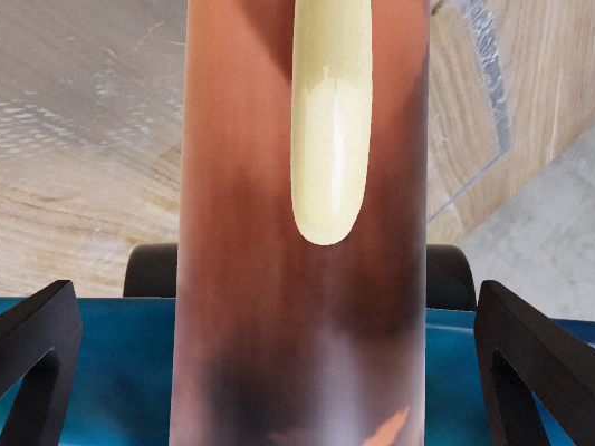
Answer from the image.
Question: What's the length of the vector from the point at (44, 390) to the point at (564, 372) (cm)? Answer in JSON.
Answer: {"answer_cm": 9.4}

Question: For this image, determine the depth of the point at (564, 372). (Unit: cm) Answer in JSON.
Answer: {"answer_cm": 10.2}

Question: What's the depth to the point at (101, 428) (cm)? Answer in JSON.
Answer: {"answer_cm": 23.1}

